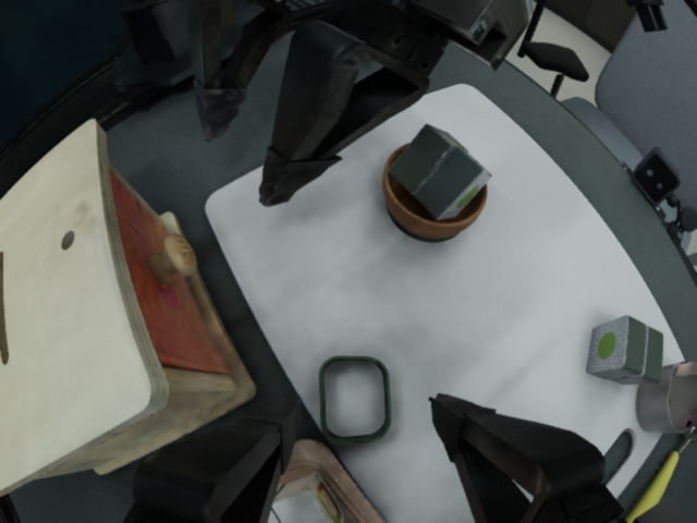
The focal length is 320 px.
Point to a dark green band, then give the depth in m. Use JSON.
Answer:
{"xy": [351, 440], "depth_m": 0.144}

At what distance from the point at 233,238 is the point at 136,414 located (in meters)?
0.15

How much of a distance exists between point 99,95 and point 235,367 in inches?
16.90

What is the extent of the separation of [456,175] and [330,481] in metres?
0.18

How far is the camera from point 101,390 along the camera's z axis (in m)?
0.07

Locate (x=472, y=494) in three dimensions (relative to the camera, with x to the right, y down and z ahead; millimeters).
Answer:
(42, 80, 82)

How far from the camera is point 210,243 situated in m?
0.21

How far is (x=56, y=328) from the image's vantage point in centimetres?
7.6

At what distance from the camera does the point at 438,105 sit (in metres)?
0.25

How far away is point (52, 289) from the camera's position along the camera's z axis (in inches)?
3.19

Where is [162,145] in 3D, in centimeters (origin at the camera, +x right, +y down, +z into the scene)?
(-17.6, -11.0, 25.0)

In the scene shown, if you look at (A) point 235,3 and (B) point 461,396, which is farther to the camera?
(A) point 235,3

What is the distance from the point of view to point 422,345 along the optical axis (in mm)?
178

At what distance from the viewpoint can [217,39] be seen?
0.357 feet

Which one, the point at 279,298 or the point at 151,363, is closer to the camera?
the point at 151,363

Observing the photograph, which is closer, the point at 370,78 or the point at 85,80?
the point at 370,78

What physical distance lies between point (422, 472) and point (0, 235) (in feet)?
0.87

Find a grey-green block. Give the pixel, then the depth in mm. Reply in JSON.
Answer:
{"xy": [620, 336], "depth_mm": 143}

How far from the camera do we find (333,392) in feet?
0.55
